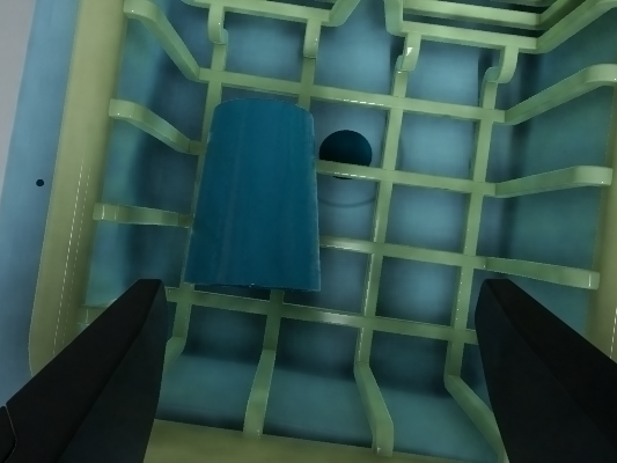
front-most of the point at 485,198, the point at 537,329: the point at 537,329
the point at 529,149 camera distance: 20.2 cm
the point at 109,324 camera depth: 8.9 cm
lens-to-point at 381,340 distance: 20.6 cm
